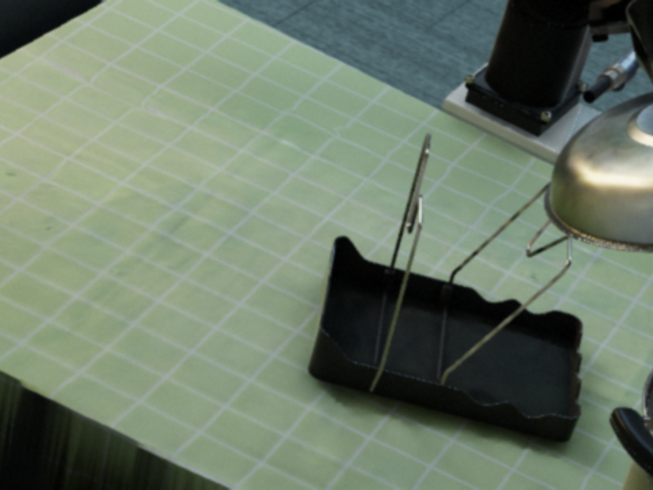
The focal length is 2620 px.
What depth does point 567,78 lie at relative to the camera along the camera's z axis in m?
2.214

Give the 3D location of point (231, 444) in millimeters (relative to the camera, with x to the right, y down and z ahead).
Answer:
(-64, 135, 1774)

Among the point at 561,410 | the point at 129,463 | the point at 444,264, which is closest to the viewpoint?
the point at 129,463

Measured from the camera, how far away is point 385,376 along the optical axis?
6.070ft

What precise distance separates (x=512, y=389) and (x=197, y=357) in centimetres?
23.4

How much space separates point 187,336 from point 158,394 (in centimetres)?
7.7

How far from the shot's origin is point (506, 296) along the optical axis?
201.5cm

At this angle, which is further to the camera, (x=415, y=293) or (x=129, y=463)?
(x=415, y=293)

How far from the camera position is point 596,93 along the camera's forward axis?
7.492 ft

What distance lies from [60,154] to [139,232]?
11.0 cm

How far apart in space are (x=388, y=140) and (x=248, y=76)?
13.3cm

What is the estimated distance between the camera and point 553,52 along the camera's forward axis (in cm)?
218.5

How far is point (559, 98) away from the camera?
2.224m

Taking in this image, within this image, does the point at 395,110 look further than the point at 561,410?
Yes

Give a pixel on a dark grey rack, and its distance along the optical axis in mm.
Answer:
[442,327], 1943 mm

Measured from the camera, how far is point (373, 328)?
192.6 centimetres

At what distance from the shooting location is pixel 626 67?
2336 mm

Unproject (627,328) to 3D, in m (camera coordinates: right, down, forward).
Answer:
(0.232, 0.064, 2.019)
